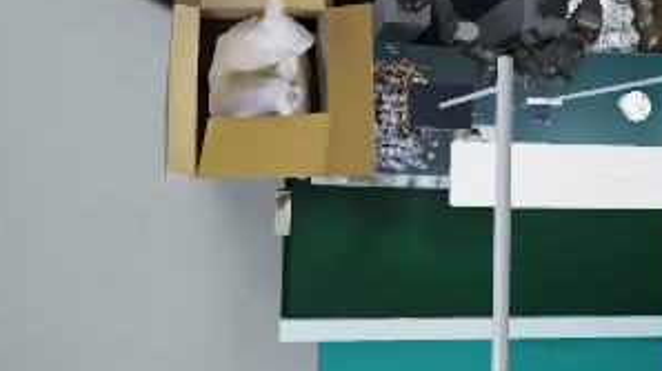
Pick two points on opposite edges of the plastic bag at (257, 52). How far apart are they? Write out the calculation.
Physical size ≈ 26.9 cm
Edges: (216, 52), (306, 52)
Size in pixels = 306 - 216 = 90 px
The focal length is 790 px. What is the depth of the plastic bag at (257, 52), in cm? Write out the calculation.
Distance from the camera = focal length · physical size / size in pixels = 790 · 26.9 / 90 = 236.1 cm
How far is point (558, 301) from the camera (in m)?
2.468
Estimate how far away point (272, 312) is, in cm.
304.5
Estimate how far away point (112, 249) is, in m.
2.969
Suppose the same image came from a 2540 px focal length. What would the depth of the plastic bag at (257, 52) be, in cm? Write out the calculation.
Distance from the camera = focal length · physical size / size in pixels = 2540 · 26.9 / 90 = 759.2 cm
